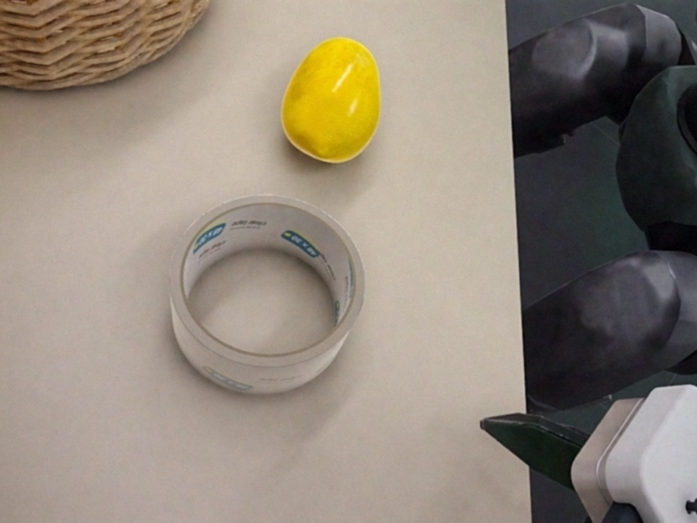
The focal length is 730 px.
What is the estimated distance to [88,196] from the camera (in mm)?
383

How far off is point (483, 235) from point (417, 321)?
69 millimetres

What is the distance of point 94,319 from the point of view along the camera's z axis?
0.358 meters

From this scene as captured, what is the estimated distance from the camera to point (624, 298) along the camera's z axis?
0.550 metres

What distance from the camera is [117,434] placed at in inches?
13.32

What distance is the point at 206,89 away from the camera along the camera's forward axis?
16.62 inches

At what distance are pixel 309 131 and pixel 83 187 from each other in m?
0.120

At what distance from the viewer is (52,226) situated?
1.223ft

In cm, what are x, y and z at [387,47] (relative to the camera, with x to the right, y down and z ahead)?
(2.5, -13.5, 46.0)

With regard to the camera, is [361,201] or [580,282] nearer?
[361,201]

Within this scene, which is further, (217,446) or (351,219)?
(351,219)

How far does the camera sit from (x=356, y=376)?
0.369 m

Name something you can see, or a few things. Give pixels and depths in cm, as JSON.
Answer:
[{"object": "tape roll", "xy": [290, 226], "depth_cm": 36.3}, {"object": "yellow fruit", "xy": [327, 121], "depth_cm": 37.5}]

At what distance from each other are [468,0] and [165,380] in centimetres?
31.9

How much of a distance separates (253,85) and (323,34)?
6.1cm

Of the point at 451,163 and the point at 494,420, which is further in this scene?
the point at 451,163

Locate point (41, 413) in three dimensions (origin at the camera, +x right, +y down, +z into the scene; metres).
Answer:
(-0.138, 0.068, 0.336)

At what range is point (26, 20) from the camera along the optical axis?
0.347 m
